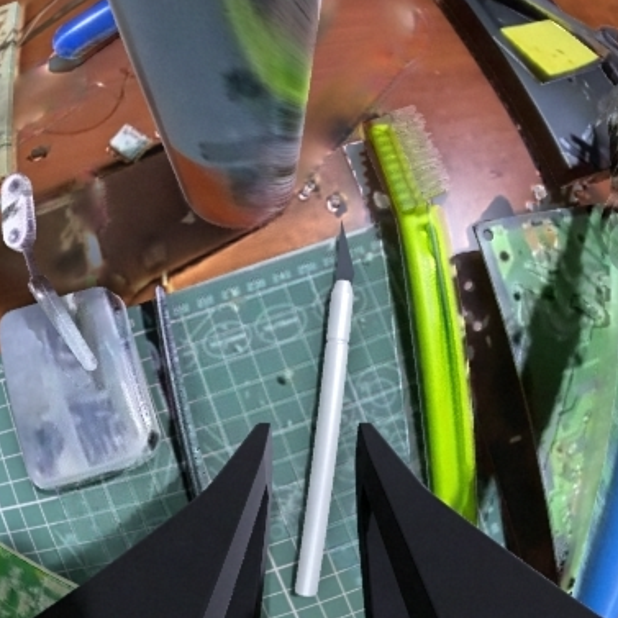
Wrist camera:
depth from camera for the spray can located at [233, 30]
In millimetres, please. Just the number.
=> 69
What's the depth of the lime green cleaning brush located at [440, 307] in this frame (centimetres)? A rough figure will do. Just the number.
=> 15
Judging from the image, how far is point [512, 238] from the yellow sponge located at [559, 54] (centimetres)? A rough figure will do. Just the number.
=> 11
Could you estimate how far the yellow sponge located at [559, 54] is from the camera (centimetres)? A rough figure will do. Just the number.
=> 18
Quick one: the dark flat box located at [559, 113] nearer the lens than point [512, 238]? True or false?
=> False
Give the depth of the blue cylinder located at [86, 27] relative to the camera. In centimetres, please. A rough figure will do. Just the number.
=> 16
